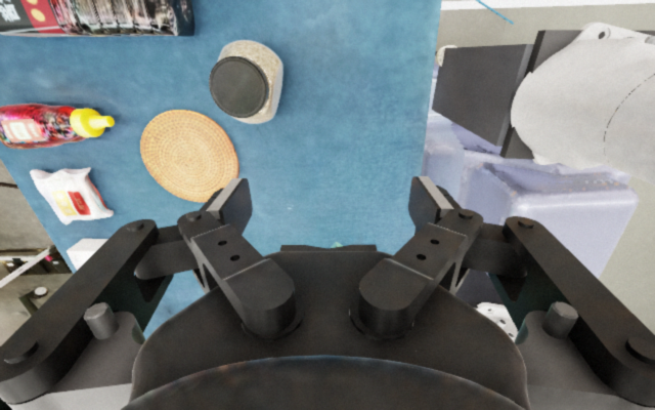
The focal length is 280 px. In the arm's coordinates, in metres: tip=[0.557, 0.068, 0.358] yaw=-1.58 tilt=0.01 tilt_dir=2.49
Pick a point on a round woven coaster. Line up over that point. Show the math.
Round woven coaster: at (189, 148)
Spot straight below the gripper: (332, 104)
Offset right in the picture ≈ -0.228 m
Offset up in the picture ≈ -0.062 m
Picture right, in the arm's axes = (cos(yaw), sin(yaw)) = (cos(-1.58), sin(-1.58)) = (-0.009, -1.000)
Picture up, in the arm's axes = (-sin(yaw), cos(yaw)) = (1.000, -0.009)
Move = offset right × picture right + offset up × picture up = -0.228 × (-0.009, -1.000) + (-0.062) × (1.000, -0.009) = (-0.060, 0.229) m
Target = tip + move = (0.557, 0.068) + (-0.060, 0.229) = (0.497, 0.297) m
Length of the move = √((-0.060)² + 0.229²) = 0.237 m
Lined up before moving (within 0.02 m)? 0.237 ≥ 0.02, so no
